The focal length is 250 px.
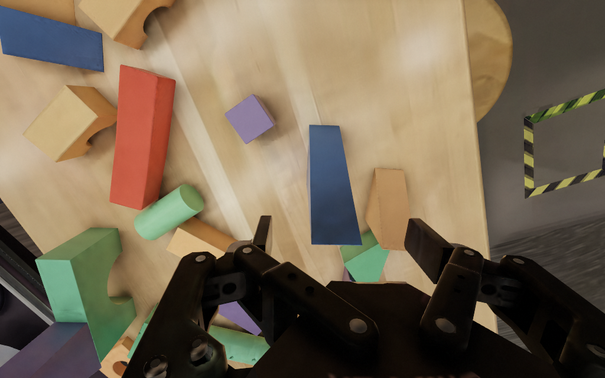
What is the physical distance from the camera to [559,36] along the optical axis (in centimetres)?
117.6

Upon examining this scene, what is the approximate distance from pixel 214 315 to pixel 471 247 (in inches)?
14.67

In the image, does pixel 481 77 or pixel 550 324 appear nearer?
pixel 550 324

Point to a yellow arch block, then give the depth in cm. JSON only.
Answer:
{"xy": [67, 110], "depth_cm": 24.9}

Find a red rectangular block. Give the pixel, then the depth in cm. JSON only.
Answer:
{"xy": [145, 114], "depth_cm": 25.3}

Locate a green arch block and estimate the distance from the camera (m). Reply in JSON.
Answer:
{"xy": [74, 275], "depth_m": 0.268}

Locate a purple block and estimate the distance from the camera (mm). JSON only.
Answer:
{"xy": [251, 120], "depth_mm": 256}

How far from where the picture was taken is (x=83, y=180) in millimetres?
311

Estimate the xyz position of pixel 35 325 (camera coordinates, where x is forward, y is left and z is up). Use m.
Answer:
(0.448, 0.484, -0.248)

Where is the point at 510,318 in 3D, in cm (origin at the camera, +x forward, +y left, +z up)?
(10.6, -8.9, -5.5)

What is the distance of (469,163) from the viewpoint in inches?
12.33

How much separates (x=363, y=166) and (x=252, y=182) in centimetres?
14.2

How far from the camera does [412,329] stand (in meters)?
0.075

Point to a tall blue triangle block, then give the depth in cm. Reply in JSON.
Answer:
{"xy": [332, 170], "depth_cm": 23.3}

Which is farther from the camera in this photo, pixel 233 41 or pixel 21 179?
pixel 21 179

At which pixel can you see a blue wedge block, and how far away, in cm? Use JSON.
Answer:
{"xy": [54, 41], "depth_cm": 24.0}

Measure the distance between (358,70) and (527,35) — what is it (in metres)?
1.468

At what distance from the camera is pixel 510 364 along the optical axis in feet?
0.216

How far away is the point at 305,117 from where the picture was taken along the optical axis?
0.292 meters

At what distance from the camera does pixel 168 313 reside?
7.5cm

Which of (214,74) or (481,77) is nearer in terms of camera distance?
(214,74)

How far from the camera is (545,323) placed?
0.090 m

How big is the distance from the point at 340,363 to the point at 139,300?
0.416m
